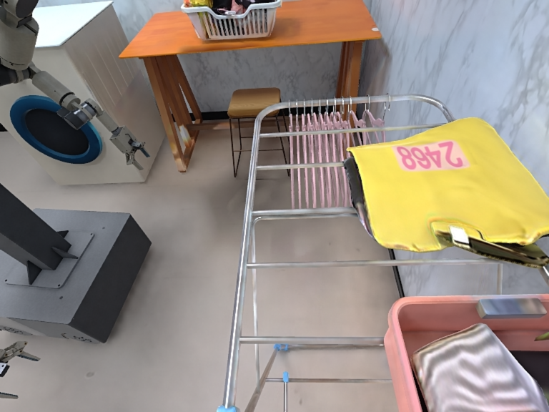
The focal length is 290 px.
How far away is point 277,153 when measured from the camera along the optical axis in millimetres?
1947

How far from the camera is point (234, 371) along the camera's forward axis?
0.359 m

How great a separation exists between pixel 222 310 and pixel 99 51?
141.7 centimetres

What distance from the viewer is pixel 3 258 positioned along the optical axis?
3.962ft

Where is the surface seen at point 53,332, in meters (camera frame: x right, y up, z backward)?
(-0.880, -0.505, -1.147)

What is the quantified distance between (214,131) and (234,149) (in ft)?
0.950

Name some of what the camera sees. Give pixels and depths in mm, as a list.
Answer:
- laundry basket (194,19): 1266 mm
- folded garment (462,237): 447 mm
- wooden stool (245,108): 1536 mm
- metal drying rack (237,317): 400 mm

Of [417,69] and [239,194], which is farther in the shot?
[239,194]

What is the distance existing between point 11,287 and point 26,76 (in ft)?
2.607

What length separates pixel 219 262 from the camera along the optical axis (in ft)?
4.745

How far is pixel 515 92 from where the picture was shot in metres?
0.587

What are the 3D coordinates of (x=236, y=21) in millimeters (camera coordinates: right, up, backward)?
(-166, 813, -1273)

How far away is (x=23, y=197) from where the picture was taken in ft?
6.152

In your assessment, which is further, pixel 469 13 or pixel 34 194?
pixel 34 194

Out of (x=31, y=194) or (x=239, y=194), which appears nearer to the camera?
(x=239, y=194)

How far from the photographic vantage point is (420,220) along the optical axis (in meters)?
0.480

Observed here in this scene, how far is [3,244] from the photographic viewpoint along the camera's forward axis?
100.5 cm

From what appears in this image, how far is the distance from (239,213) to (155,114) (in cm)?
100.9
